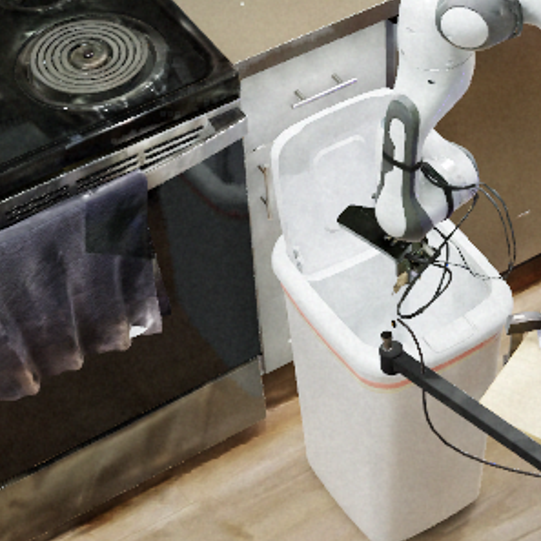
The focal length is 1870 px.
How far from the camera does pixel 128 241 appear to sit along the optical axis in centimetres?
305.5

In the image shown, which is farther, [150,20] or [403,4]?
[150,20]

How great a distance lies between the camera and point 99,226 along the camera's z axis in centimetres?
299.0

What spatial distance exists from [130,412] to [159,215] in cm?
46.4

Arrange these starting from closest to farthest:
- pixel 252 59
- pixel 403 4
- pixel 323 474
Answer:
pixel 403 4 < pixel 252 59 < pixel 323 474

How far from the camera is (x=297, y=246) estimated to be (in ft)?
10.568

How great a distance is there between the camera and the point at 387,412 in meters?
3.159

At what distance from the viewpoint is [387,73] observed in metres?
3.316

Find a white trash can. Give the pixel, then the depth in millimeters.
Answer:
(379, 496), 3355 millimeters

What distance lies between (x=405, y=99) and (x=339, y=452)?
89.0 centimetres

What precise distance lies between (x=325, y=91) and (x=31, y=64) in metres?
0.494

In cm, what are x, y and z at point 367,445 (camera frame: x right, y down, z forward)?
(16.9, 30.6, 325.7)

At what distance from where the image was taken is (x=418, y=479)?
335.3cm

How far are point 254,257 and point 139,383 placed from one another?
30.9 centimetres

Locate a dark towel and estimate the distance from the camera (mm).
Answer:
(17, 332), 3031 mm

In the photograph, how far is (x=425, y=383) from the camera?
2.443 meters

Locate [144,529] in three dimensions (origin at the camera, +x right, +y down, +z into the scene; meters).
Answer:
(-0.238, 0.491, 3.549)

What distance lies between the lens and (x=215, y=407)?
3568mm

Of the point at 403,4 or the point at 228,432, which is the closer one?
the point at 403,4
